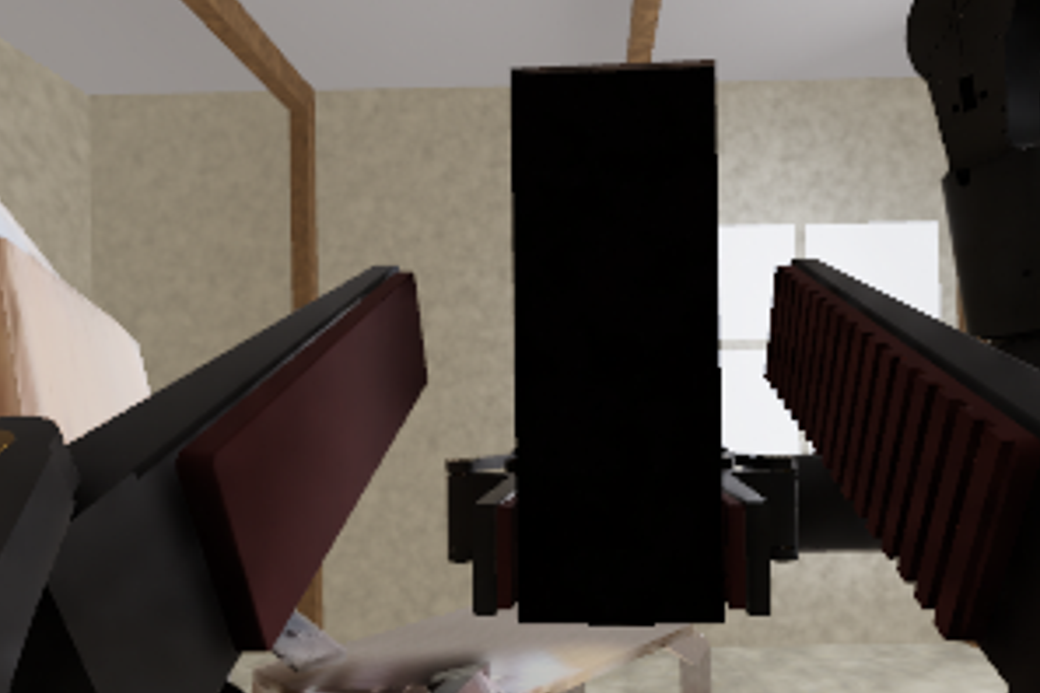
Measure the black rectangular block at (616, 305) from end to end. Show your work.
Real span ≈ 12.2 cm
Edges: (613, 63), (620, 622)
Span in pixels = sqrt((620 - 613)^2 + (622 - 63)^2) = 559 px
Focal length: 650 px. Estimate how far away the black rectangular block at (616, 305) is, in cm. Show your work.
Distance from the camera = focal length * real span / span in pixels = 650 * 12.2 / 559 = 14.2 cm
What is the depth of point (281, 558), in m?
0.06
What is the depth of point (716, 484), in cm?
14.1
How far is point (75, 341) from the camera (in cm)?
24.0
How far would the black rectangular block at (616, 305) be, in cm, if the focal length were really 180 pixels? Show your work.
Distance from the camera = focal length * real span / span in pixels = 180 * 12.2 / 559 = 3.9 cm
